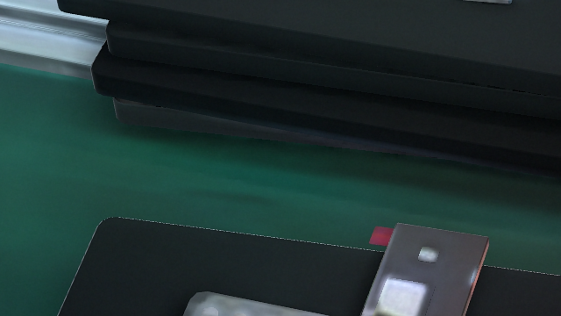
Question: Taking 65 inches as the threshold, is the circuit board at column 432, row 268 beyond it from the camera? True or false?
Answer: False

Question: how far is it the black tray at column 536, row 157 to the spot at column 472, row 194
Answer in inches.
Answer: About 1.7 inches

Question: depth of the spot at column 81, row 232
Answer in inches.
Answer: About 30.8 inches

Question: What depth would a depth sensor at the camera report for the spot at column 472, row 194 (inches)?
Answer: About 30.7 inches

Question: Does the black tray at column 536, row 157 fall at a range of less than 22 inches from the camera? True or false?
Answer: False

